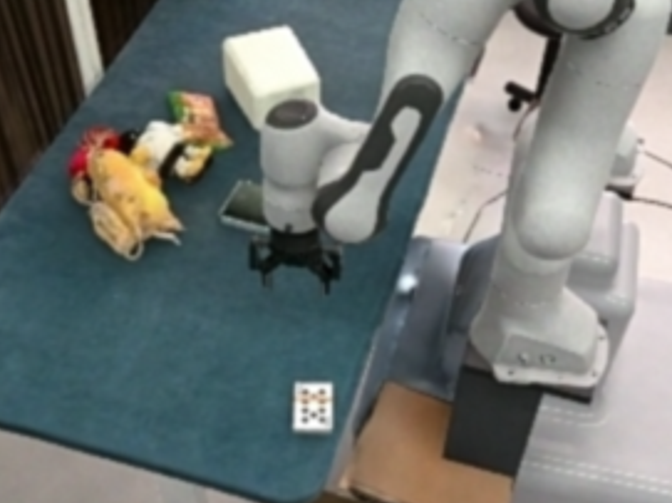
Of the spot at pixel (311, 30) and the yellow plush toy seen at (140, 209), nearest the camera position is the yellow plush toy seen at (140, 209).
Of the spot at pixel (53, 313) and the spot at pixel (68, 154), nearest the camera position is the spot at pixel (53, 313).
The distance from the yellow plush toy seen at (140, 209) to the spot at pixel (407, 422) is 0.62 metres.
From the viewpoint of this photo, the spot at pixel (623, 288) is 1.69 metres away.
From the viewpoint of this photo, the spot at pixel (598, 303) is 1.68 metres away.
The camera depth at the spot at pixel (407, 422) is 1.75 metres.
Judging by eye, the spot at pixel (383, 415) is 1.76 metres from the camera.
The estimated distance from the spot at pixel (311, 30) to the spot at pixel (598, 303) is 0.91 metres.
